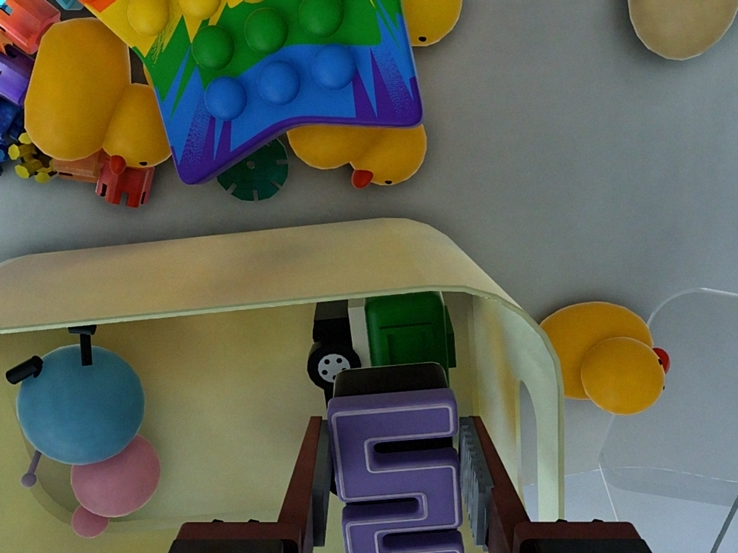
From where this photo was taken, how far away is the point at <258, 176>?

27.0 cm

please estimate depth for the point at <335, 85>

20.5 cm

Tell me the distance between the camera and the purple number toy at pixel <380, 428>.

21.0 cm

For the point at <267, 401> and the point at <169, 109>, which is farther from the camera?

the point at <267, 401>

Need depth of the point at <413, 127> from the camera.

21.0 cm

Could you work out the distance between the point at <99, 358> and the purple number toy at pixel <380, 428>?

12.9 cm

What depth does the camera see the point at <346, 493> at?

21.9 cm

